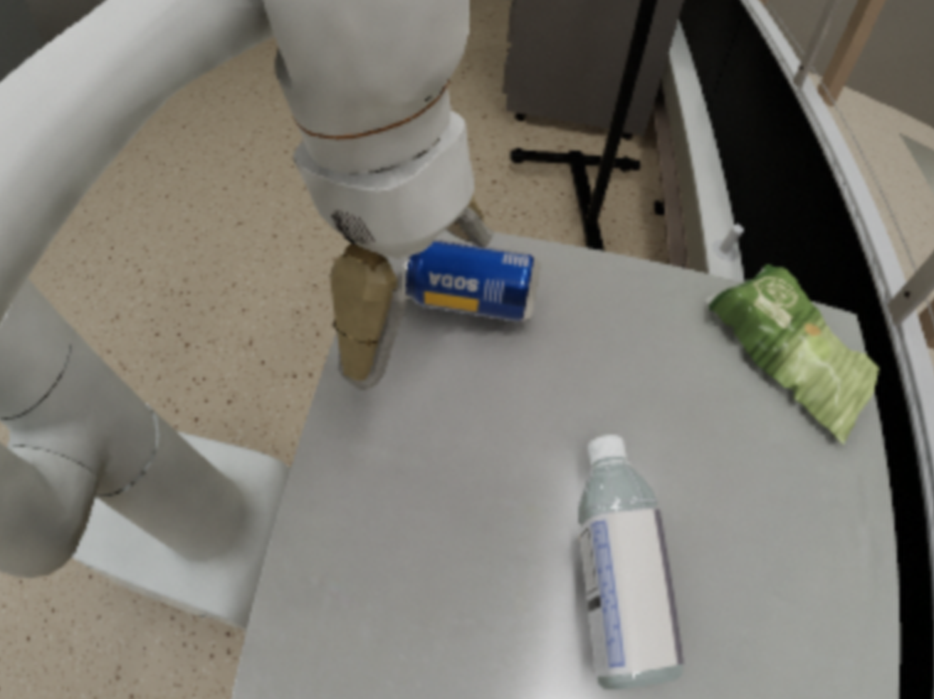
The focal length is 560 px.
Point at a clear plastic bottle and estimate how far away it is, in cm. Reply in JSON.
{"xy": [626, 603], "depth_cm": 36.2}
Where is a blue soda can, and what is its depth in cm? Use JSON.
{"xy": [441, 277], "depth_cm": 48.6}
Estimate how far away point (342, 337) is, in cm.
34.6
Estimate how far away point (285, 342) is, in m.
1.553
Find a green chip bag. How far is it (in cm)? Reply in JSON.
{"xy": [789, 332], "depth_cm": 50.7}
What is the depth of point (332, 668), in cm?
38.7
